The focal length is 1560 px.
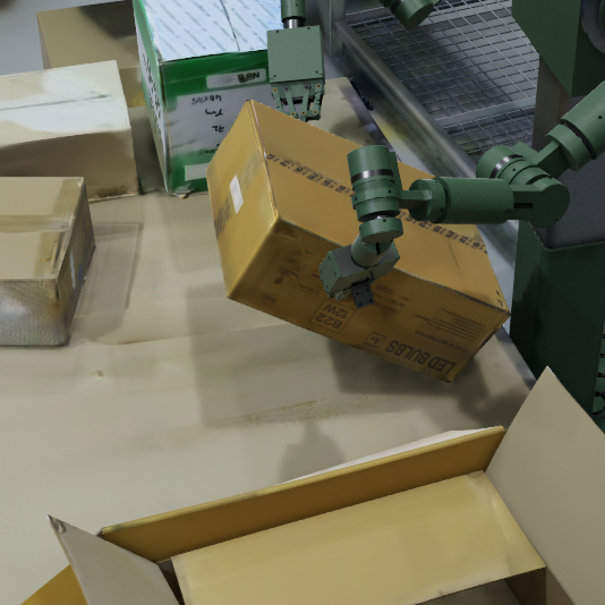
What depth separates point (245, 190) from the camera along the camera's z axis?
7.883ft

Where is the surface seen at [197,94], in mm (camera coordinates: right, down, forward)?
(-192, -382, 2854)

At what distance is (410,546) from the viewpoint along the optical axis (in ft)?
6.666

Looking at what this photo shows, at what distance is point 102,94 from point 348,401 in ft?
2.783

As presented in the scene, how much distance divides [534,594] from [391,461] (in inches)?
10.17

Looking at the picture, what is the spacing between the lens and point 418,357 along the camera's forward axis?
8.058ft

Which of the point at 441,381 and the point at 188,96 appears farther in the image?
the point at 188,96

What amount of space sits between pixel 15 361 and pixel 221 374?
0.349m

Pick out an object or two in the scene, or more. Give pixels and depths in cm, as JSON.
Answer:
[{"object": "large open cardboard box", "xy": [414, 457], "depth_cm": 208.8}, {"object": "cream cardboard box", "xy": [27, 118], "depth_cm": 291.8}]

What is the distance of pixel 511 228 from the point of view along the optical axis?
423.1 cm

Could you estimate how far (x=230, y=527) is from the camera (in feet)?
6.710

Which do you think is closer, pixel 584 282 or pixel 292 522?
pixel 292 522

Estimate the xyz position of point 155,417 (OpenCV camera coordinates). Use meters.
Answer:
(-0.236, 0.185, 2.503)

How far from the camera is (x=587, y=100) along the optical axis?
2200 millimetres

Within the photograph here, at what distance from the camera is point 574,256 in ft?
9.443

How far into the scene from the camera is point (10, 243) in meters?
2.634

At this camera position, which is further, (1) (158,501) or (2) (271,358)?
(2) (271,358)

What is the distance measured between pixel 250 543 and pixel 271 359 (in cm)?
61.1
